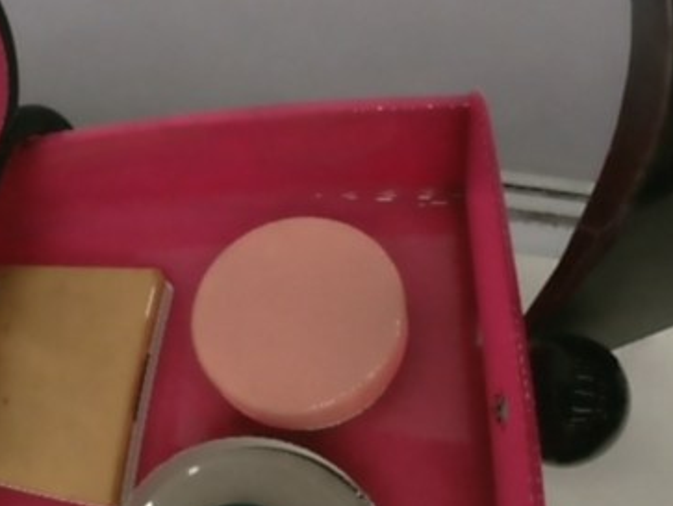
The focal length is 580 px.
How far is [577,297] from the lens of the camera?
114 millimetres

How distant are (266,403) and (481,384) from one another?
0.184 ft

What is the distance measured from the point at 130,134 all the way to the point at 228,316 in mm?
65

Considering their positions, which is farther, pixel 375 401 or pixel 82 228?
pixel 82 228

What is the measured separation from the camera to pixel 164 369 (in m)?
0.158

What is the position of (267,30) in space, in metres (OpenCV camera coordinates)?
(-0.037, -0.115, 0.286)

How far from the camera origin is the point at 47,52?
32.2 centimetres

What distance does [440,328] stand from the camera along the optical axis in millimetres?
155

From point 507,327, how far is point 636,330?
0.044 meters

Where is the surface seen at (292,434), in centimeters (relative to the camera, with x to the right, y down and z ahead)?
(-1.2, 4.7, 14.5)

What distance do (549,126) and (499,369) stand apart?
0.218 meters

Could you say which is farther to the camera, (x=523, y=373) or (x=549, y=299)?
(x=549, y=299)

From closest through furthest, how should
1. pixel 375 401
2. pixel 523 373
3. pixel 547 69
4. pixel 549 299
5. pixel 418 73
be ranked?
pixel 523 373 < pixel 549 299 < pixel 375 401 < pixel 547 69 < pixel 418 73

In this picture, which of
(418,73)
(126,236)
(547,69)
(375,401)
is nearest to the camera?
(375,401)

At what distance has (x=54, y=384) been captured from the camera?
0.147m

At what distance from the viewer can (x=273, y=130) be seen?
16.3cm

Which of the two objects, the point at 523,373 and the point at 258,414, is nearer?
the point at 523,373

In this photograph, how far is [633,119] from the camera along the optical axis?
3.56 inches

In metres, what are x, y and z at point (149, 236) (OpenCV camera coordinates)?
(-0.061, -0.006, 0.184)

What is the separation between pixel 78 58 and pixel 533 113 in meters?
0.271

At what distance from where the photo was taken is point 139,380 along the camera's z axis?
0.487 ft

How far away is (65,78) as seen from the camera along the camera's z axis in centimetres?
34.1

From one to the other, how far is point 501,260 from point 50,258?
149 millimetres
